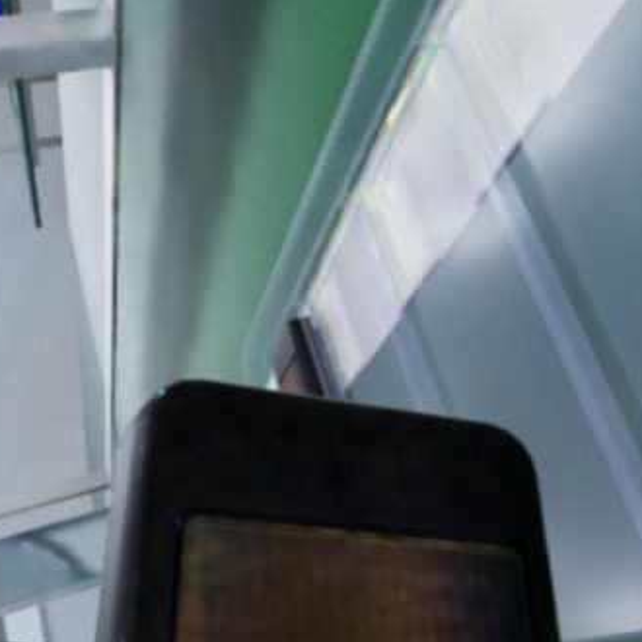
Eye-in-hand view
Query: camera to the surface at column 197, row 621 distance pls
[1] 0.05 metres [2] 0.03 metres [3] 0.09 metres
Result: 3
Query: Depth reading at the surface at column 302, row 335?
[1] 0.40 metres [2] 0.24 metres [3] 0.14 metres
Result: 1
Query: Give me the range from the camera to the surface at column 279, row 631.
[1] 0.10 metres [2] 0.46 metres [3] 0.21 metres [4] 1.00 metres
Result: 1
